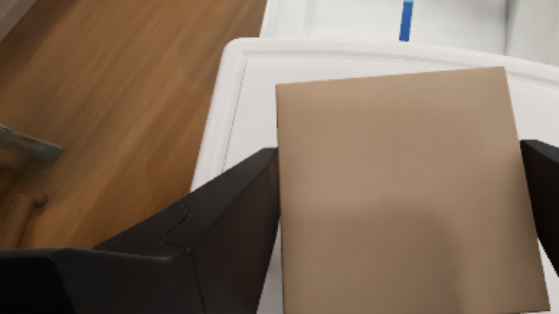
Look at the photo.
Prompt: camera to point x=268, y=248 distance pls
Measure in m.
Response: About 0.099 m from the camera.

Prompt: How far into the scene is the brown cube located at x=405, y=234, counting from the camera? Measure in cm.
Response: Roughly 9.8 cm from the viewpoint.

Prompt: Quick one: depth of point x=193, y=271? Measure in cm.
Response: About 6.6 cm from the camera.

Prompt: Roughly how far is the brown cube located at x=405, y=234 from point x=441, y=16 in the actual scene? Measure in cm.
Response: Best guess: 23.3 cm.

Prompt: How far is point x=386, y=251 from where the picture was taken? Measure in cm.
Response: Somewhere near 9.8 cm.

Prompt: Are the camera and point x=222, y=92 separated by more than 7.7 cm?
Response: yes

